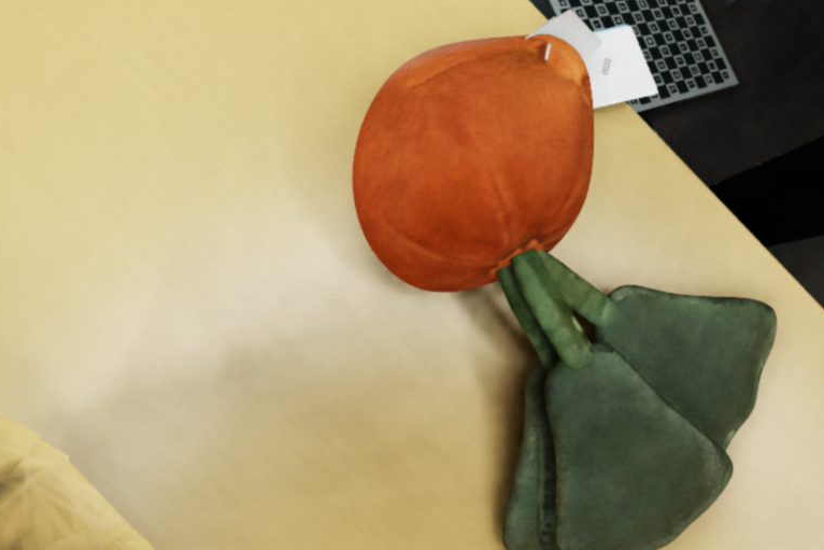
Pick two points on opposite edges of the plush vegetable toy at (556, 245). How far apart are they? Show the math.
True size ≈ 18.2 cm
Endpoints: (464, 41), (685, 530)
Size in pixels = √((685 − 464)² + (530 − 41)²) = 537 px
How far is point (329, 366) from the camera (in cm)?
25.7
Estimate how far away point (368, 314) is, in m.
0.26
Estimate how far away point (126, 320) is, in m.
0.25
